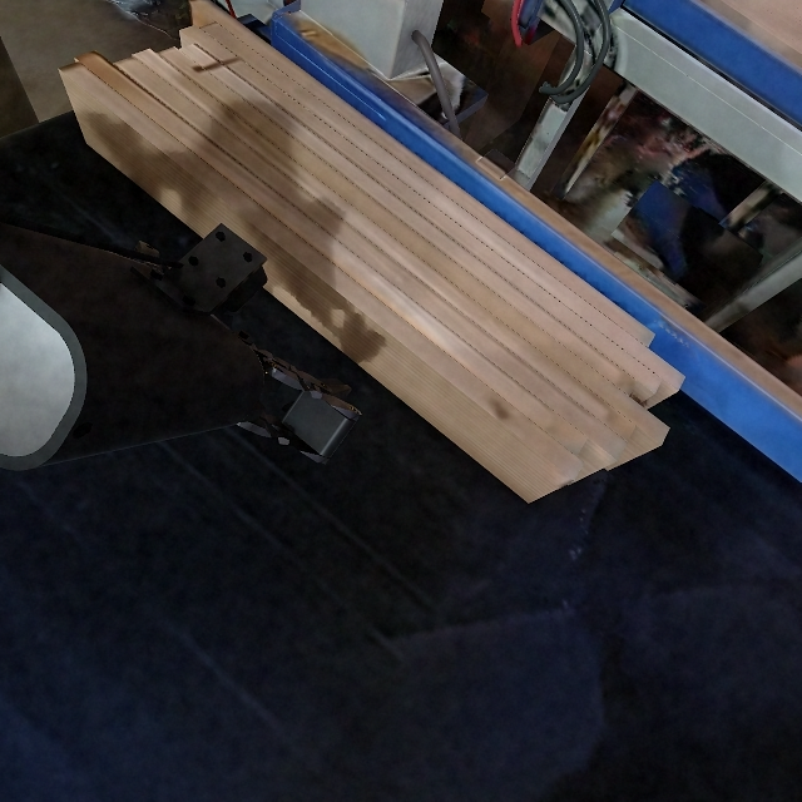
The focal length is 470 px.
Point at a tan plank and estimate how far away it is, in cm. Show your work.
Pixel: (132, 153)
Endpoints: (69, 96), (561, 487)
Apparent size = sqrt((561 - 69)^2 + (487 - 96)^2) = 628 px
True size ≈ 50.3 cm
Depth = focal length * true size / apparent size = 470 * 50.3 / 628 = 37.6 cm
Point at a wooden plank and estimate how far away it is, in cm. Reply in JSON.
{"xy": [516, 277], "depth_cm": 39.7}
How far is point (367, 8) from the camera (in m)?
0.451
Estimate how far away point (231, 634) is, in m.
0.296
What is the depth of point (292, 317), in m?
0.405
